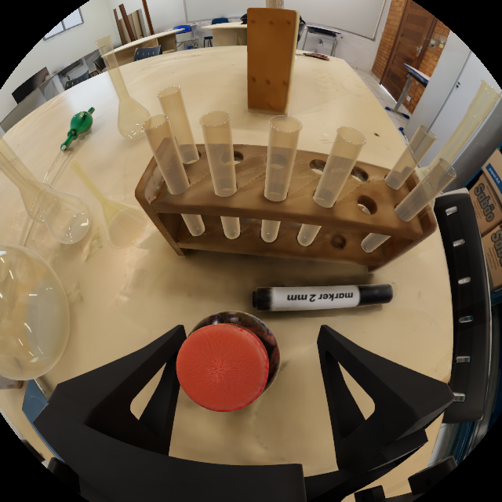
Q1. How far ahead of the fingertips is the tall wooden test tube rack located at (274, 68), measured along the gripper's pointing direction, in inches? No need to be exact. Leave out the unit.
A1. 7

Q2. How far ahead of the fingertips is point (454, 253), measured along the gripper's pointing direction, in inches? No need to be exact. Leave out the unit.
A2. 6

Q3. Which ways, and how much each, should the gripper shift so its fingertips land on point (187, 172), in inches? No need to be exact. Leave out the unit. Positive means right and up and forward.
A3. -2, +3, +2

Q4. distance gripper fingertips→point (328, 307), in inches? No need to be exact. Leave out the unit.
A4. 3

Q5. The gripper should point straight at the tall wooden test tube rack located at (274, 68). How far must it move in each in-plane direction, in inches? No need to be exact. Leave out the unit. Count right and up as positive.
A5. +1, +9

